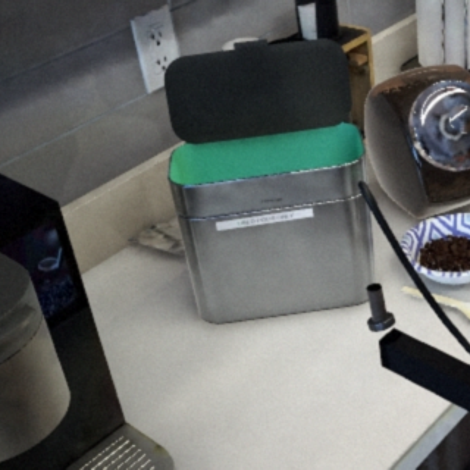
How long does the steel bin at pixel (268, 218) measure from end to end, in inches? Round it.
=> 14
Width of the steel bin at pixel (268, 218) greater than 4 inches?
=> Yes
